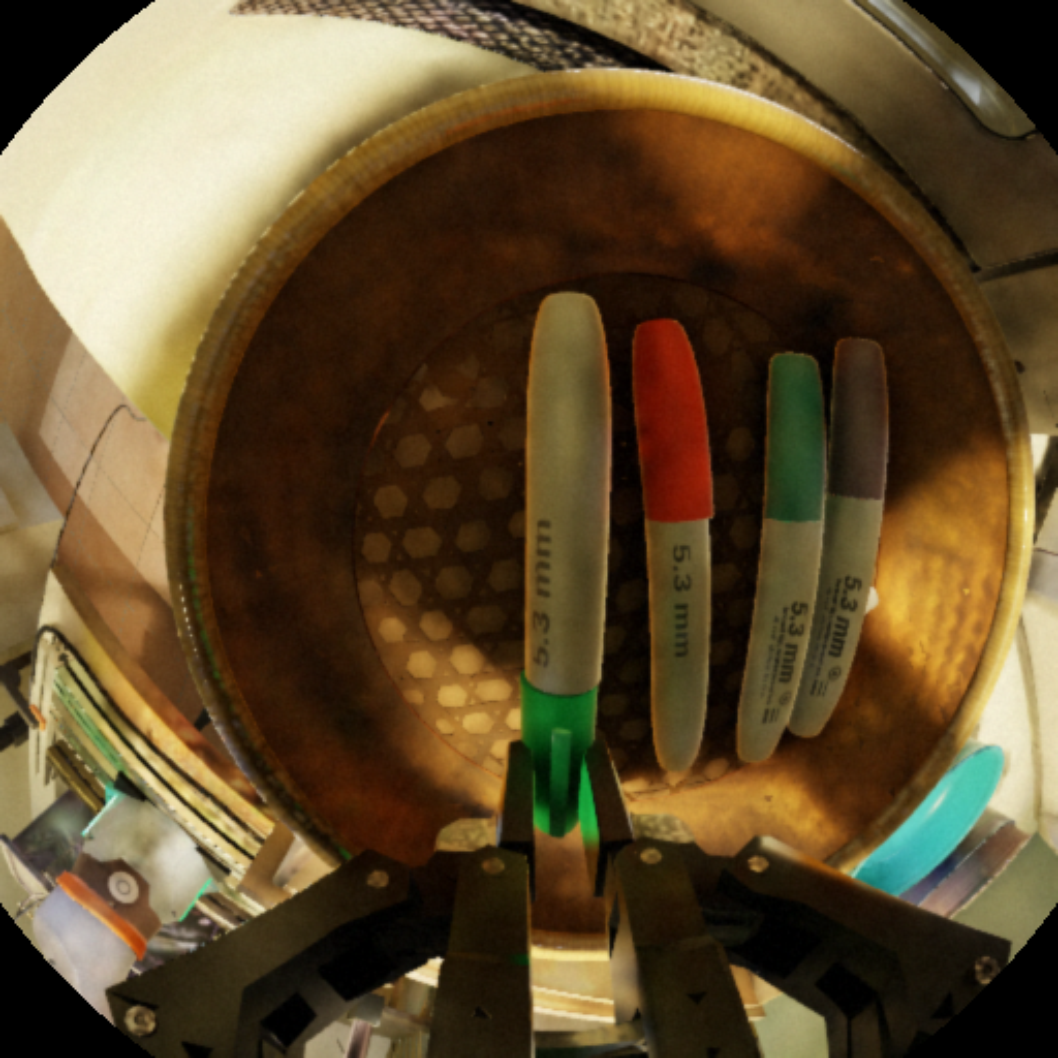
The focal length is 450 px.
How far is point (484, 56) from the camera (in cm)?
9.9
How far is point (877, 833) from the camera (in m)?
0.095
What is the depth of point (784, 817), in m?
0.124
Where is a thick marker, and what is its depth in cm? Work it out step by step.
Location: (556, 693)
Edge pixels: (527, 564), (607, 566)
Span in pixels = √((607 - 527)² + (566 - 564)²) = 80 px
True span ≈ 1.6 cm
Distance from the camera = focal length × true span / span in pixels = 450 × 1.6 / 80 = 9.0 cm
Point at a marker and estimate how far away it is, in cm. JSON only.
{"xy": [773, 697], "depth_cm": 11.9}
